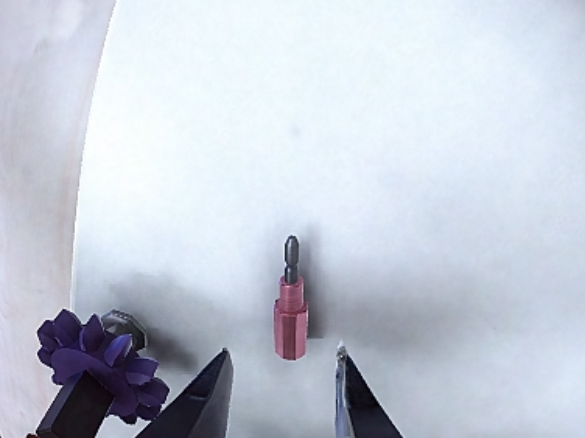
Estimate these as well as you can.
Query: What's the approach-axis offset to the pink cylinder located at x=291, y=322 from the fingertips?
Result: 0.5 in
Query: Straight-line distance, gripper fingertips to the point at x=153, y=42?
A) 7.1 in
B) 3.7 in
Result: B)
